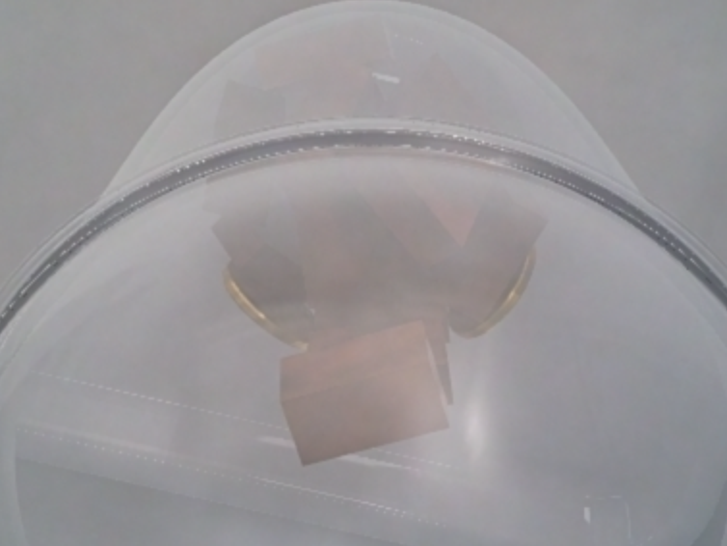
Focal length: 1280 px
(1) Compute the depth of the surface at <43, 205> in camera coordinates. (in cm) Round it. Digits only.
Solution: 29
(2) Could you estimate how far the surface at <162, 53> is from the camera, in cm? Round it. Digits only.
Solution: 27
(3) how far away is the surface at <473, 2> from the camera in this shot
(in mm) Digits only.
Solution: 271
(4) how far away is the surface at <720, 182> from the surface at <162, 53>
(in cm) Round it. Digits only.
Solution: 13
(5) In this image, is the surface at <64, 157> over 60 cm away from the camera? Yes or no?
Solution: No
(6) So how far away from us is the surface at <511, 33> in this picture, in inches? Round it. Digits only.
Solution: 11
